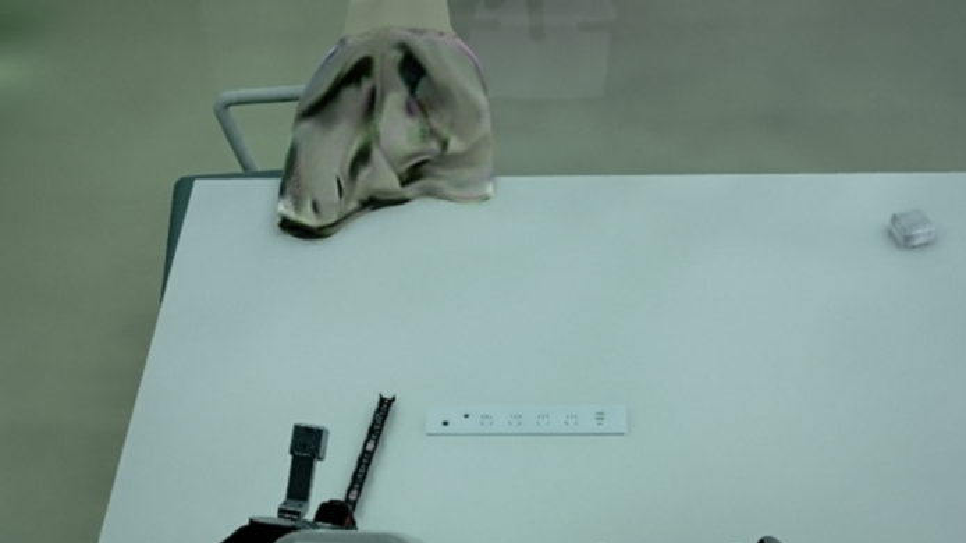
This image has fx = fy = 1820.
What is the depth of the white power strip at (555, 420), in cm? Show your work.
True size ≈ 29.8 cm
Opposite edges: (425, 420), (626, 420)
Size in pixels = 626 − 425 = 201 px
Distance = focal length × true size / size in pixels = 1820 × 29.8 / 201 = 269.8 cm
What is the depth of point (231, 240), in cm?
304.2
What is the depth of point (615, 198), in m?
3.084
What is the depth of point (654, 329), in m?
2.844
